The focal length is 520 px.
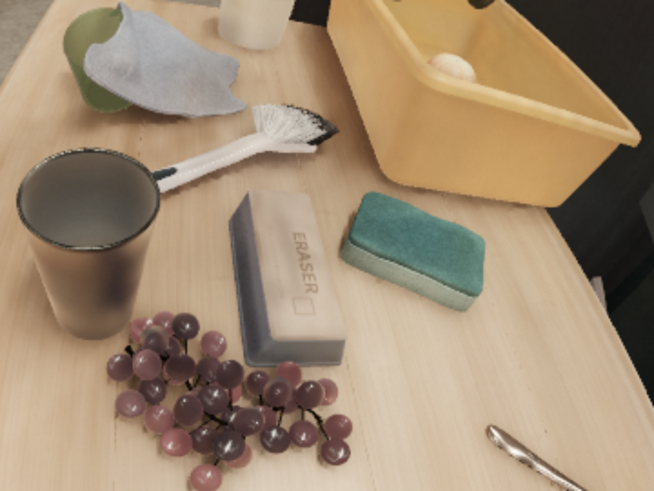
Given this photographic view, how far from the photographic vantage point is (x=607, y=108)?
1.672 ft

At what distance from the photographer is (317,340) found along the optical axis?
0.30m

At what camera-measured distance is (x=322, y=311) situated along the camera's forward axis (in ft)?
1.03

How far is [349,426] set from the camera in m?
0.29

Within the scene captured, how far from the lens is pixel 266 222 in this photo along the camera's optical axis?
1.158 feet

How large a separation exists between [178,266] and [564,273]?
1.209 feet

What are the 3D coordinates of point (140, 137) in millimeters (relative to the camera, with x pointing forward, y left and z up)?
(427, 164, 95)

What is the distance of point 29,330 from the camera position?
274mm

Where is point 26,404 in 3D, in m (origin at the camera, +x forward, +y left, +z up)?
(0.244, 0.164, -0.092)

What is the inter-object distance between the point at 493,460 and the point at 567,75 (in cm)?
47.1

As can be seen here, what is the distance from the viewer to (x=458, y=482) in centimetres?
29.8

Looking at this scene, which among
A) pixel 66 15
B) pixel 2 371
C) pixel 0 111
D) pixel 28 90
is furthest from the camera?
pixel 66 15

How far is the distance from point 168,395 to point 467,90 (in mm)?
312

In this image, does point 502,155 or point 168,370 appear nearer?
point 168,370

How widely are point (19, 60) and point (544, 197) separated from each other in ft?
1.93

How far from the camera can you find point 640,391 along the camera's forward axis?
1.321 ft

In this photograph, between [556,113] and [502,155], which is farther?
[502,155]
